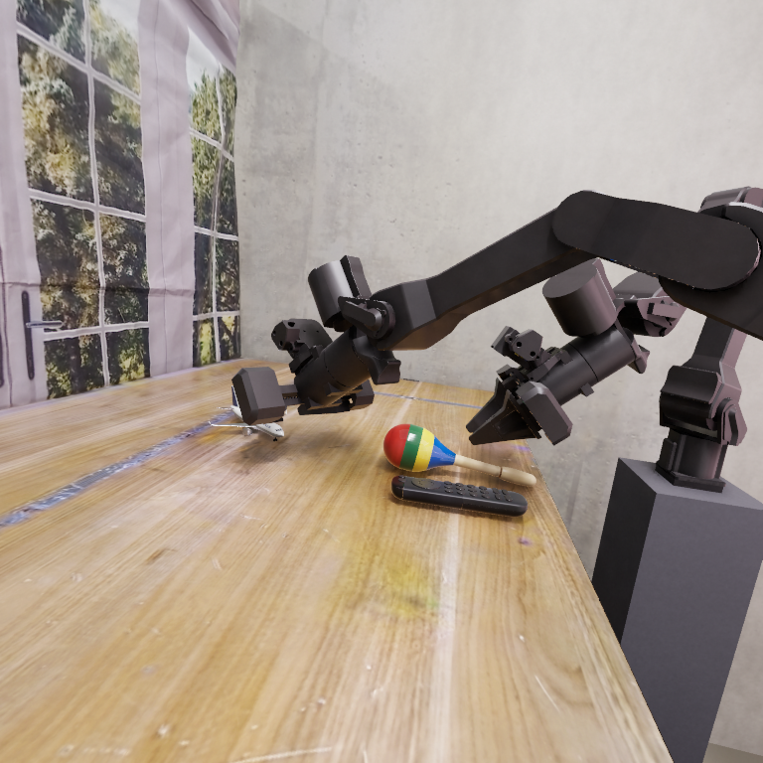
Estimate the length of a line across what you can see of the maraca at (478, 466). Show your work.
Real size ≈ 19.1 cm
Endpoints: (384, 440), (535, 483)
Size in pixels = √((535 - 384)² + (483 - 440)²) = 157 px
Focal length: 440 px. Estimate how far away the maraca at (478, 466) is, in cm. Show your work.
Distance = focal length · real size / size in pixels = 440 · 19.1 / 157 = 53.5 cm
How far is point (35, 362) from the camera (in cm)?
64.9
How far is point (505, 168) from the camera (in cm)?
107.3
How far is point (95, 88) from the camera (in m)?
0.691
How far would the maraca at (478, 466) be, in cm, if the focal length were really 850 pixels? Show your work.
Distance = focal length · real size / size in pixels = 850 · 19.1 / 157 = 103.4 cm
